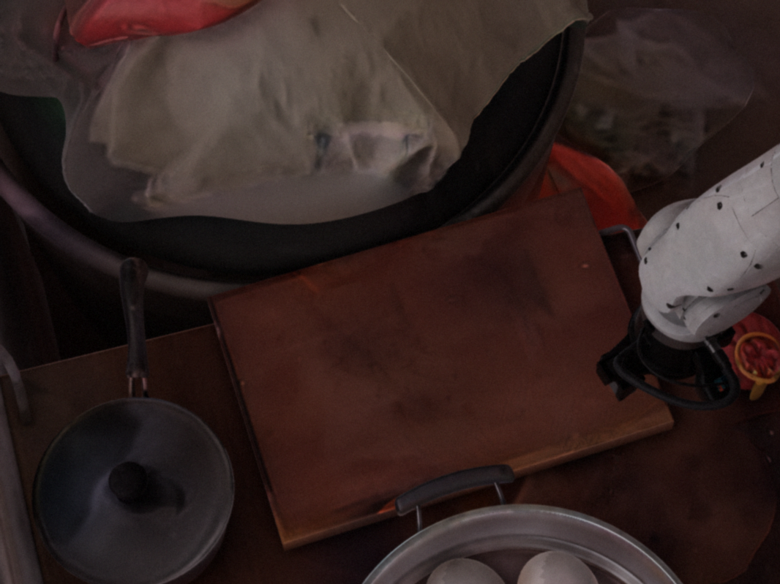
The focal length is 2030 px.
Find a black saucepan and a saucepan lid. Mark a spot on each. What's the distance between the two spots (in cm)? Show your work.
Black saucepan: at (131, 297), depth ≈ 193.3 cm
Saucepan lid: at (173, 499), depth ≈ 185.2 cm
Offset in the image plane ≈ 19.2 cm
Depth offset = 193.3 - 185.2 = 8.1 cm
Distance = √(offset in the image plane² + depth offset²) = √(19.2² + 8.1²) = 20.8 cm
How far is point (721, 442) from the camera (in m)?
1.986
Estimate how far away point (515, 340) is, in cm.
200.1
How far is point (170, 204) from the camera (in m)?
1.975
